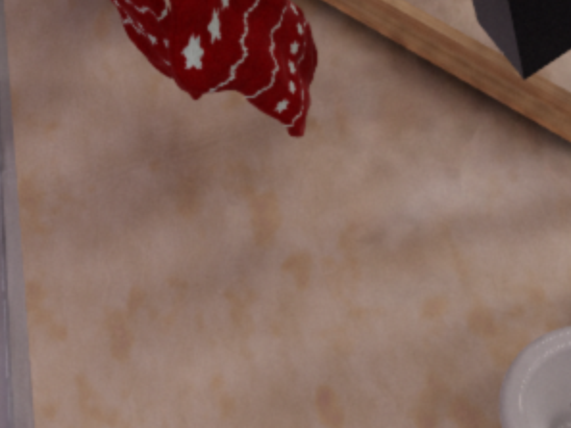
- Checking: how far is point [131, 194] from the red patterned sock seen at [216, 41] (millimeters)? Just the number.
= 289
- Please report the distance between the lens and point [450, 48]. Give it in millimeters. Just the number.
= 722
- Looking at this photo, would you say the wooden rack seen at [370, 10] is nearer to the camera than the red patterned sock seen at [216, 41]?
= nope
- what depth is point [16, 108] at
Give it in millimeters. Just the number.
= 802
